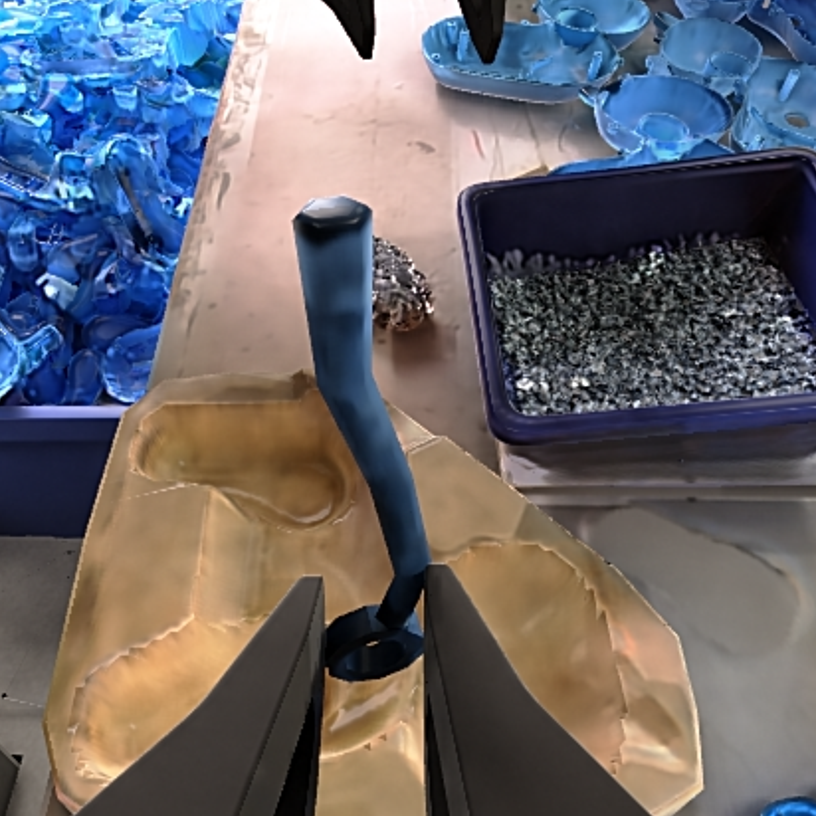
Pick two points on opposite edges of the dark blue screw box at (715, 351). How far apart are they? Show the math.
Real size: about 14.6 cm
Edges: (692, 158), (731, 483)
Size in pixels = sqrt((731 - 692)^2 + (483 - 158)^2) = 327 px
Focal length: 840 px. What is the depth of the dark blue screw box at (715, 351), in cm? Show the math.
Distance from the camera = focal length * real size / size in pixels = 840 * 14.6 / 327 = 37.5 cm
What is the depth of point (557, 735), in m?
0.067
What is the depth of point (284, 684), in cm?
8.0
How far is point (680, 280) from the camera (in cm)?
38.9
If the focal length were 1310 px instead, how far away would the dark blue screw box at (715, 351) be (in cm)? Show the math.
Distance from the camera = focal length * real size / size in pixels = 1310 * 14.6 / 327 = 58.5 cm
